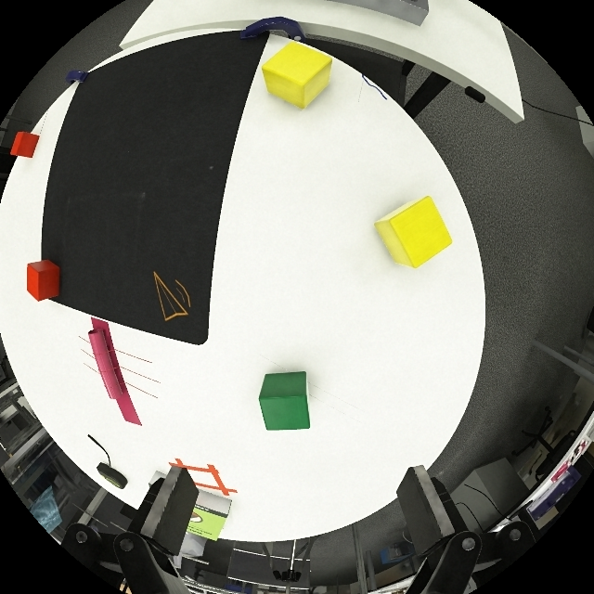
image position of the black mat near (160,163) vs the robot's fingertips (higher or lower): higher
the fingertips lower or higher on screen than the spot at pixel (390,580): higher
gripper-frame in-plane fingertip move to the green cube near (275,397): 2.2 centimetres left, 5.5 centimetres down
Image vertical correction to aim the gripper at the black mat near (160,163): up
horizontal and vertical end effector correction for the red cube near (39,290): 39.2 centimetres left, 5.6 centimetres up
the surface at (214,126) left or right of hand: left
